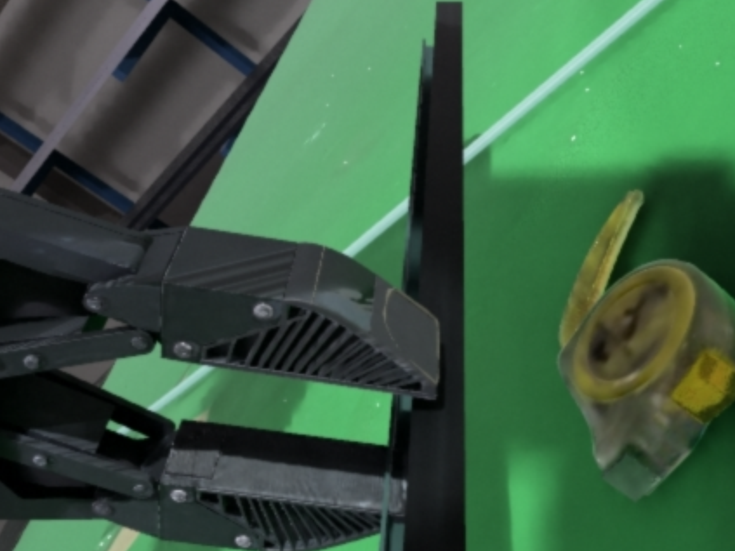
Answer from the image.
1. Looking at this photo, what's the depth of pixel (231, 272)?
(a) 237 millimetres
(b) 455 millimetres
(a)
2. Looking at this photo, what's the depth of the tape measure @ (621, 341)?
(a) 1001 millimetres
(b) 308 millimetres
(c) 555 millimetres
(b)
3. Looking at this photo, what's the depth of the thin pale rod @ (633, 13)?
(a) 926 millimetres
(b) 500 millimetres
(b)
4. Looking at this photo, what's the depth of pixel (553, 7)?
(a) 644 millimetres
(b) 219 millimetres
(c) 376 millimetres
(a)
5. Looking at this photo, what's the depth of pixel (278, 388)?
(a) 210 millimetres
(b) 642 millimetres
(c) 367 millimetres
(b)
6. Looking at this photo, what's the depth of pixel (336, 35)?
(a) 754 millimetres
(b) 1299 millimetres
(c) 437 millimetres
(b)
